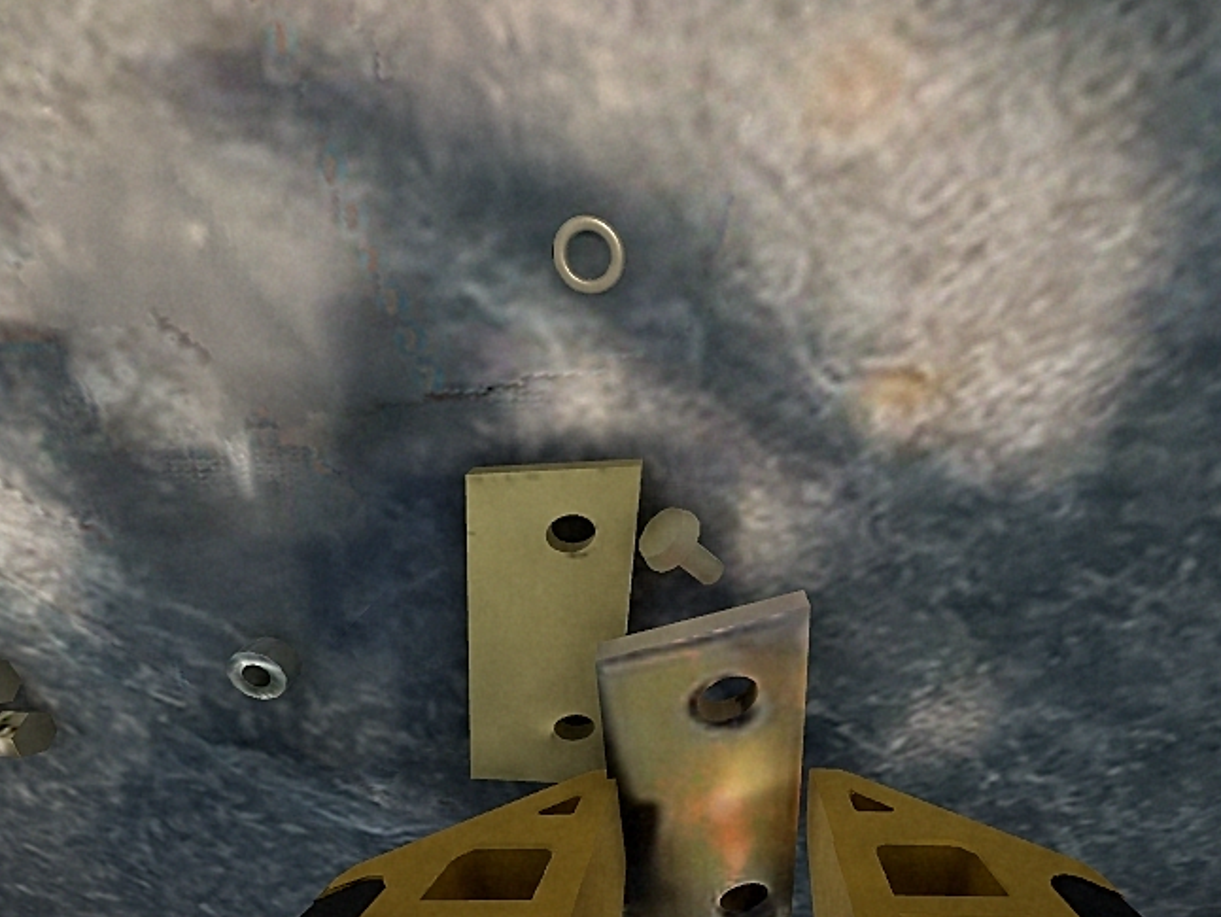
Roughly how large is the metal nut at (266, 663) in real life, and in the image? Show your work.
Physical size ≈ 1.2 cm
Opposite edges: (241, 689), (287, 643)
Apparent size = sqrt((287 - 241)^2 + (689 - 643)^2) = 65 px
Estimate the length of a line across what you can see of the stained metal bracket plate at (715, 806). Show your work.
Physical size ≈ 2.5 cm
Opposite edges: (618, 789), (800, 771)
Apparent size = sqrt((800 - 618)^2 + (789 - 771)^2) = 183 px
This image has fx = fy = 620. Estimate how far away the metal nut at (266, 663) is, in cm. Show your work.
Distance = focal length * physical size / apparent size = 620 * 1.2 / 65 = 11.4 cm
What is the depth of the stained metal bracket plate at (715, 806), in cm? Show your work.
Distance = focal length * physical size / apparent size = 620 * 2.5 / 183 = 8.5 cm
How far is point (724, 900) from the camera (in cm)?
9.9
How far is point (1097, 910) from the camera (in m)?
0.055
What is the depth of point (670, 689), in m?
0.078
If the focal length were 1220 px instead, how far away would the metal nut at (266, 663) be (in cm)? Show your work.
Distance = focal length * physical size / apparent size = 1220 * 1.2 / 65 = 22.5 cm
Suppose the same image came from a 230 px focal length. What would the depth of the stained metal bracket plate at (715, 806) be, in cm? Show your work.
Distance = focal length * physical size / apparent size = 230 * 2.5 / 183 = 3.1 cm
